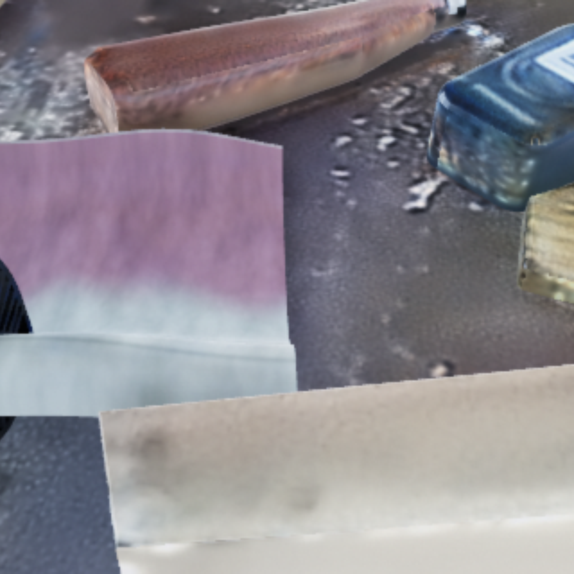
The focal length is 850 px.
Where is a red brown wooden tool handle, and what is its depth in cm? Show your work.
Location: (196, 69)
Edge pixels: (271, 16), (286, 103)
Apparent span = √((286 − 271)² + (103 − 16)²) = 88 px
Real span ≈ 3.1 cm
Distance from the camera = focal length × real span / apparent span = 850 × 3.1 / 88 = 29.9 cm
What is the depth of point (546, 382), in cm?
14.2
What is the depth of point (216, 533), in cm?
12.1
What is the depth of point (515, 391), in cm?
14.0
